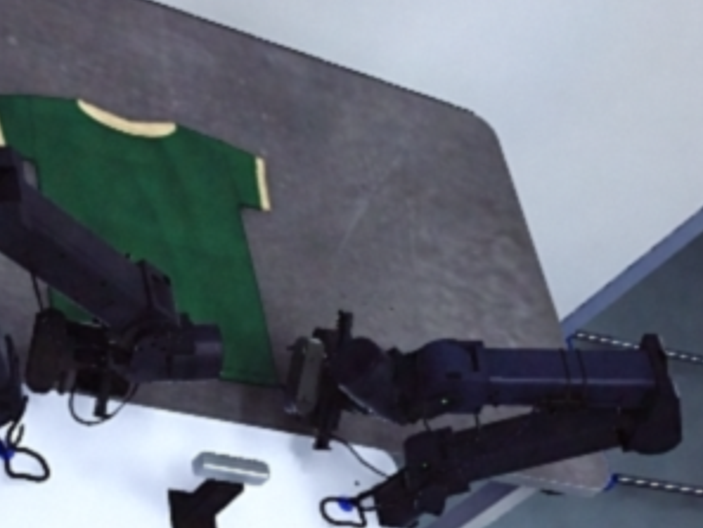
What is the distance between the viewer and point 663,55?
2343 mm

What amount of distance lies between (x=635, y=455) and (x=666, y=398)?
6.574 feet

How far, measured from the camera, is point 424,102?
228.5 centimetres

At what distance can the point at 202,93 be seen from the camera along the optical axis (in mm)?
1933

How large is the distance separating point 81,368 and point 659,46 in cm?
140.4

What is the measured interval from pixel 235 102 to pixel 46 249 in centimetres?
94.5

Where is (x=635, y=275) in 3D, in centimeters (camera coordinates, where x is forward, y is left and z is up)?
(289.5, -62.7, -2.9)

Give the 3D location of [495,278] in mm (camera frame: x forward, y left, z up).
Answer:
(2087, -232, -24)

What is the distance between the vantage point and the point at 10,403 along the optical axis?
123.1cm

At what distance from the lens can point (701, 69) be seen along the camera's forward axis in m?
2.393

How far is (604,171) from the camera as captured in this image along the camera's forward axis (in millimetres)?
2581

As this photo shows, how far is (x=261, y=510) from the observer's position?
150.0 cm

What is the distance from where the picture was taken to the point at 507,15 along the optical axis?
7.172 ft

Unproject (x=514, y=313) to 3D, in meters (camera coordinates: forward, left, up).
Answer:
(2.058, -0.259, -0.081)

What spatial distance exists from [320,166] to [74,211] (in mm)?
496

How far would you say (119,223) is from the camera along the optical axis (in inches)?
65.12

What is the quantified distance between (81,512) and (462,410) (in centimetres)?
44.1

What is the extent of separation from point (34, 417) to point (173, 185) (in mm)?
484
